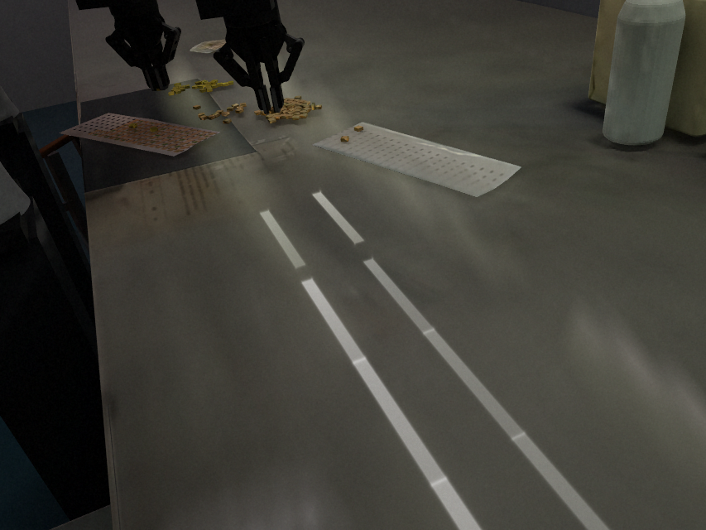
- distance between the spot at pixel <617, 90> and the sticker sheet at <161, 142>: 67 centimeters
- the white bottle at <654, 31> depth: 66 centimeters
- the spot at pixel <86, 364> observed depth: 85 centimeters
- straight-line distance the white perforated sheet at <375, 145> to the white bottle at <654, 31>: 37 centimeters
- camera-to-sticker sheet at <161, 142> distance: 94 centimeters
